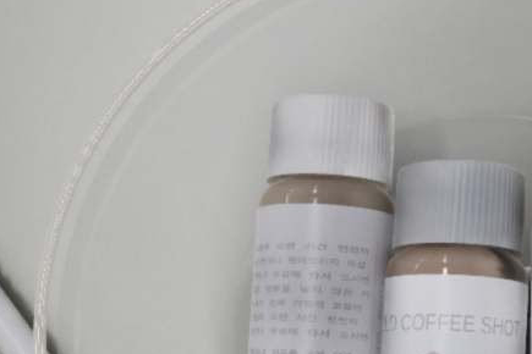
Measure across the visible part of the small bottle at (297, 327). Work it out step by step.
Actual span ≈ 2.2 cm
Edge pixels: (249, 325), (381, 333)
Span in pixels = √((381 − 249)² + (333 − 325)²) = 132 px
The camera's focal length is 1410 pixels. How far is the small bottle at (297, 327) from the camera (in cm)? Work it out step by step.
Distance from the camera = focal length × actual span / span in pixels = 1410 × 2.2 / 132 = 23.5 cm
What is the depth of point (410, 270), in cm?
22.6
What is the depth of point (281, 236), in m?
0.229
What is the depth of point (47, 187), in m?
0.288
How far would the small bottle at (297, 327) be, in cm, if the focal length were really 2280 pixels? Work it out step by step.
Distance from the camera = focal length × actual span / span in pixels = 2280 × 2.2 / 132 = 38.0 cm
